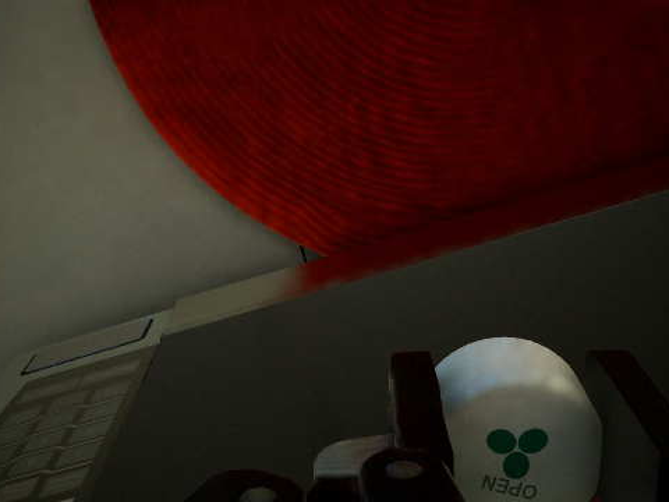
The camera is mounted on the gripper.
Looking at this photo, is pixel 385,490 or pixel 513,59 farther from where the picture was taken?
pixel 513,59
Looking at this photo, is pixel 370,484 or pixel 424,84 farther from where the picture was taken?
pixel 424,84
Estimate the distance from the camera to pixel 20,214. Report lengths in cm. Leave out the unit.
50.9
distance camera pixel 634,32
Report lengths in cm. Leave out the unit.
47.2
What depth does the camera see pixel 11,140 at? Report lengths in cm. Leave out the unit.
49.7
If you measured straight from pixel 424,84 to pixel 11,140 with a ruler, what would you get? Report lengths in cm. Leave out the unit.
20.9
